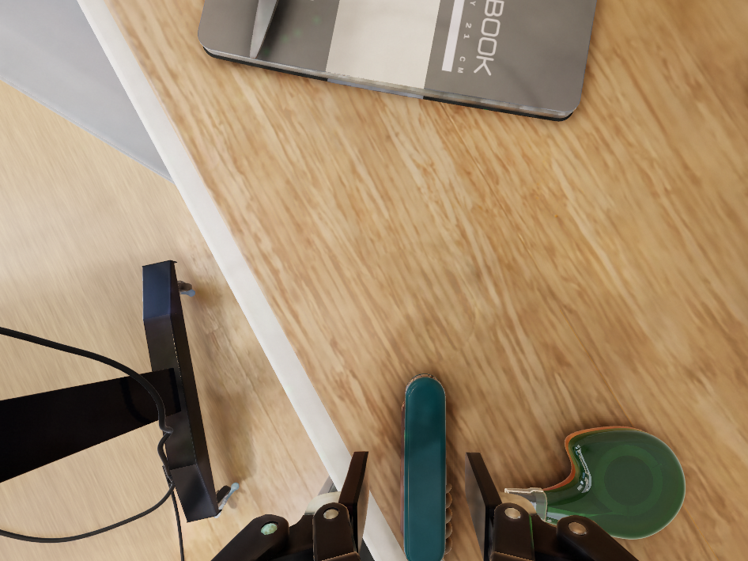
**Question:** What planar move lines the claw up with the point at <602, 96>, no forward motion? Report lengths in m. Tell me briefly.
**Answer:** That's 0.105 m right and 0.191 m up.

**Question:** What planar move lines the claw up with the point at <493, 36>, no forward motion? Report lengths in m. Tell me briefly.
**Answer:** That's 0.043 m right and 0.221 m up.

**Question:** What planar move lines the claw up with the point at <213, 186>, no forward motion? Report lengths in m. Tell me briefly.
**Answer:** That's 0.112 m left and 0.141 m up.

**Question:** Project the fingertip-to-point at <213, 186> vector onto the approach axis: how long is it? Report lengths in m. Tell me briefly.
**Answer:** Something like 0.038 m.

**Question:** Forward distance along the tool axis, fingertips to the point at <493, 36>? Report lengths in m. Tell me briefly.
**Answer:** The point at <493, 36> is 0.041 m ahead.

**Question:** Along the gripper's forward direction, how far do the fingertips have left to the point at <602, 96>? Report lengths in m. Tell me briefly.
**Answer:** 0.043 m from the fingertips.

